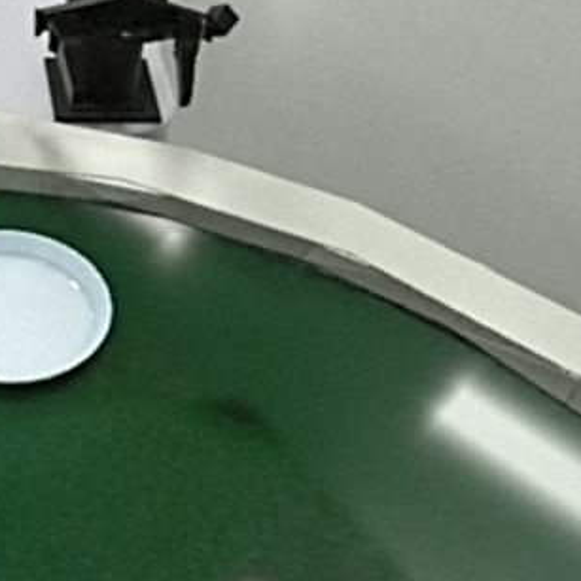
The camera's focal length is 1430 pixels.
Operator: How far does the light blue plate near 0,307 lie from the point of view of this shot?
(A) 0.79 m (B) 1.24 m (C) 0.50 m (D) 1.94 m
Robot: (B)
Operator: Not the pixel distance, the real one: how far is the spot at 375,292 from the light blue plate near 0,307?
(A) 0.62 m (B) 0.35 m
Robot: (B)
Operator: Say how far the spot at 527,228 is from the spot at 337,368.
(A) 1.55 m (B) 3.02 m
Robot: (A)
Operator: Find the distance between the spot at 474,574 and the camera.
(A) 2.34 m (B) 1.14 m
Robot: (B)
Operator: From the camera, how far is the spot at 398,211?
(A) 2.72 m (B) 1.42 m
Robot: (A)
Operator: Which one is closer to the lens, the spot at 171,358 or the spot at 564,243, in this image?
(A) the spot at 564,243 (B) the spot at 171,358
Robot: (B)
